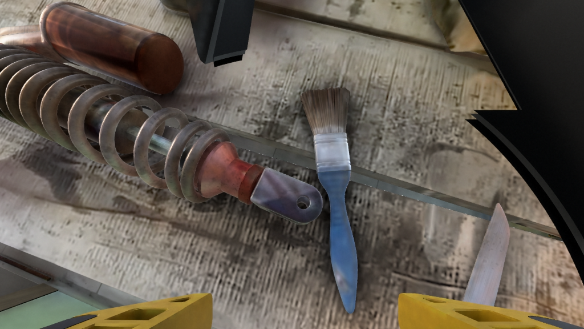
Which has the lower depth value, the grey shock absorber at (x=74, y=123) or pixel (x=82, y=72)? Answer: grey shock absorber at (x=74, y=123)
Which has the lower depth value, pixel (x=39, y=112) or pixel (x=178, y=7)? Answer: pixel (x=39, y=112)
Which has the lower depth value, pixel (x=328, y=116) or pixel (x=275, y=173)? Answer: pixel (x=275, y=173)
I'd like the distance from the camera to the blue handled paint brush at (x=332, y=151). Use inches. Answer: 6.6
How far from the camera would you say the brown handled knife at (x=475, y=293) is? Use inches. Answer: 5.7
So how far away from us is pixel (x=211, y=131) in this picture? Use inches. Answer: 5.3
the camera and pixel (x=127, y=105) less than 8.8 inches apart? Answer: Yes.
